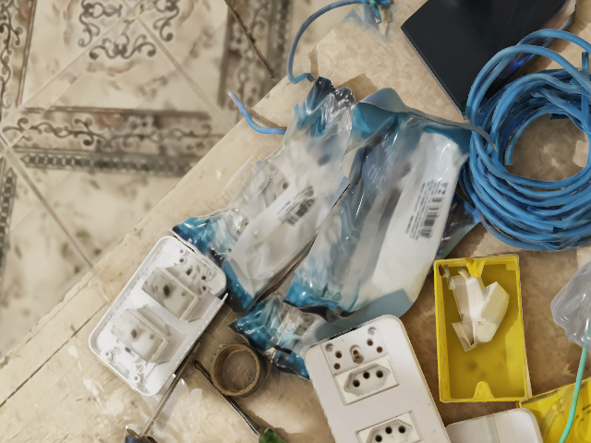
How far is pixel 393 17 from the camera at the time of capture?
2.844ft

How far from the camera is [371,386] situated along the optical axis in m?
0.774

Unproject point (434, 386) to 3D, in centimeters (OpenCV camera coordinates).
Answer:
(11.0, 13.0, 80.5)

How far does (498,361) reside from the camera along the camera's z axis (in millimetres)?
794

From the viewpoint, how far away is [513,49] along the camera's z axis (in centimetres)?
73.9

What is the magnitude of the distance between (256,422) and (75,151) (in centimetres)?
102.3

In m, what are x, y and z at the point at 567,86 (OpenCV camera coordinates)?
(0.197, -0.098, 0.738)

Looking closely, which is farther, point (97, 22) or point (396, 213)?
point (97, 22)

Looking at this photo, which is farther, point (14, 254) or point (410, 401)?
point (14, 254)

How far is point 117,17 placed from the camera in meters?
1.780

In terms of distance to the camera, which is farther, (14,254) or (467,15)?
(14,254)

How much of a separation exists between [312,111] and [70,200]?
38.90 inches

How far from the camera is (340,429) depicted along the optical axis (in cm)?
77.0

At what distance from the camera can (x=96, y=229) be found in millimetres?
1722

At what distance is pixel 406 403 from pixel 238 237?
19.3cm

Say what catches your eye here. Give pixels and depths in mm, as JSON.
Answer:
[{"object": "white socket plate", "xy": [136, 341], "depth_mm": 847}, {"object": "blue handled screwdriver", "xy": [160, 405], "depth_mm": 847}, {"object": "plastic packet", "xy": [304, 167], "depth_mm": 835}, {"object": "blue wire coil", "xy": [585, 99], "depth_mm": 751}, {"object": "green wire", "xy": [584, 355], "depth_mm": 750}]

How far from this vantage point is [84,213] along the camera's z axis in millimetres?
1733

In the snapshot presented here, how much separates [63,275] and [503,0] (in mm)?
1098
